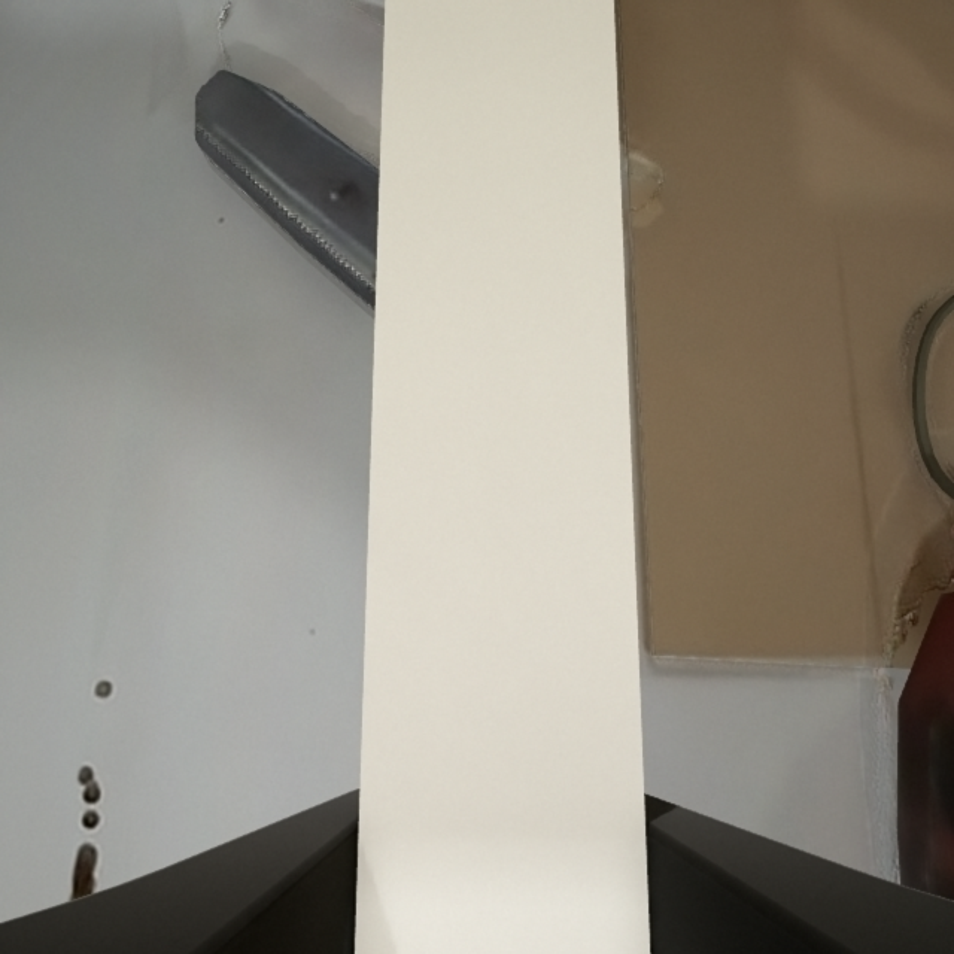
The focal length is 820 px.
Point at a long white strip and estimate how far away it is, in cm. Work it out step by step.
Pixel: (531, 438)
Edge pixels: (369, 477), (631, 477)
Apparent size = 631 - 369 = 262 px
Actual size ≈ 1.7 cm
Distance = focal length · actual size / apparent size = 820 · 1.7 / 262 = 5.3 cm
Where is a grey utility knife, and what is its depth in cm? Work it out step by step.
Pixel: (294, 170)
Edge pixels: (269, 224), (342, 141)
Apparent size = √((342 - 269)² + (224 - 141)²) = 111 px
Actual size ≈ 3.4 cm
Distance = focal length · actual size / apparent size = 820 · 3.4 / 111 = 25.1 cm
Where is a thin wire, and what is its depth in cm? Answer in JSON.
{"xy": [920, 406], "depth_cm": 23.6}
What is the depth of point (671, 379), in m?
0.24
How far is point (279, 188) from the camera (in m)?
0.24
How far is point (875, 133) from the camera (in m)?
0.26
